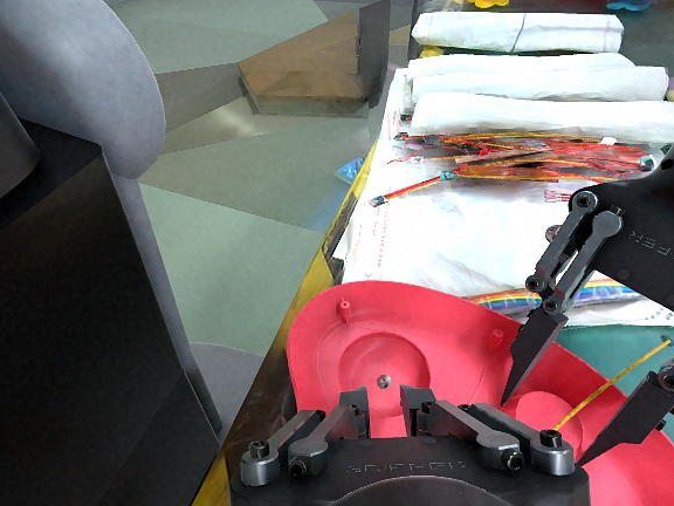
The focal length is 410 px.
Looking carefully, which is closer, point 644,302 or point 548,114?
point 644,302

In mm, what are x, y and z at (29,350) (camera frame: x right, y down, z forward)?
(-159, 51, 216)

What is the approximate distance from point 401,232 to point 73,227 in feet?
0.77

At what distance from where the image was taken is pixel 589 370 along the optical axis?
218mm

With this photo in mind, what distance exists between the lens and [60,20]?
0.20 m

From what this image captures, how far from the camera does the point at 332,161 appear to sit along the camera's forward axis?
1704 millimetres

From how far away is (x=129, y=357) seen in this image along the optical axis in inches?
12.23

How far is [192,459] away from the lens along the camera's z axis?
0.50 m

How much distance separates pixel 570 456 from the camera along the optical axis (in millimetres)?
102

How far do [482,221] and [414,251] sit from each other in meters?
0.07

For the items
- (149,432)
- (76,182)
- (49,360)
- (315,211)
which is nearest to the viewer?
(76,182)

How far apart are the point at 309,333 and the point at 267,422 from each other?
0.189 feet

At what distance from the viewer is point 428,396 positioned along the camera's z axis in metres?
0.18

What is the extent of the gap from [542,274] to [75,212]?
0.24 m

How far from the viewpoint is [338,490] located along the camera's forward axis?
102mm

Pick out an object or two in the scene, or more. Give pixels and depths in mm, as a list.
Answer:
- white rolls (599, 109): 397 mm
- white roll (507, 38): 609 mm

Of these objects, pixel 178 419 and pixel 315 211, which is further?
pixel 315 211

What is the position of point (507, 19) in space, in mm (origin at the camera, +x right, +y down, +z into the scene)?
(259, -354, 617)
